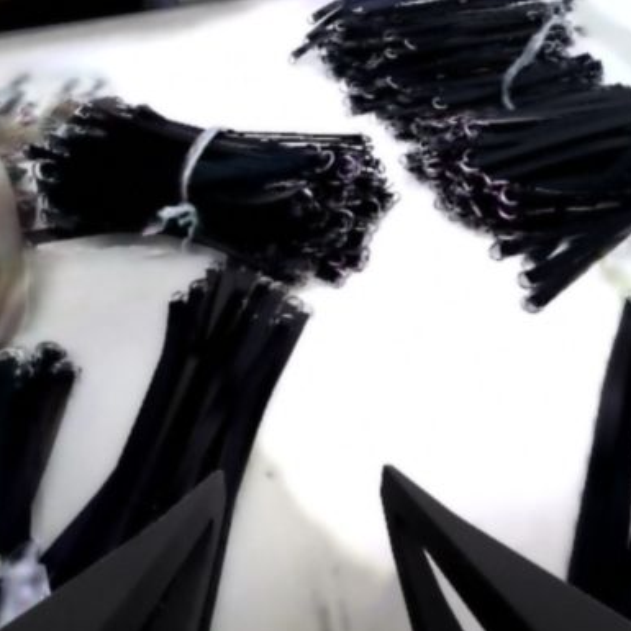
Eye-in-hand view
- Distance (the spot at pixel [210, 208], the black ringed strap at [195, 297]): 11 centimetres
- the spot at pixel [27, 625] distance from the spot at pixel [235, 195]: 34 centimetres
- the black ringed strap at [195, 297] range from camera: 32 centimetres
- depth to the spot at pixel [625, 72]: 60 centimetres
- camera range to the spot at pixel [263, 384]: 28 centimetres
